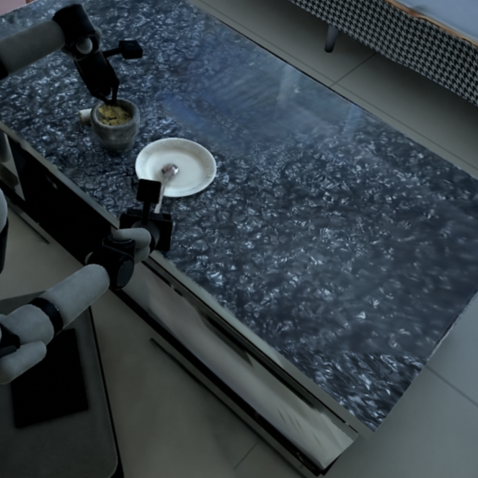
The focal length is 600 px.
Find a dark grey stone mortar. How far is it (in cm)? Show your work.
Position in the image: (104, 111)
Edge pixels: (91, 125), (139, 125)
Span in the image = 139 - 91 = 48 px
Actual span ≈ 10.6 cm
Depth = focal length × actual span / span in the image = 600 × 10.6 / 48 = 132.5 cm
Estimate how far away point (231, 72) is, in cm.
163.2
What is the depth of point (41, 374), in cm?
131.4
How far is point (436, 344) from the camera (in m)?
1.180
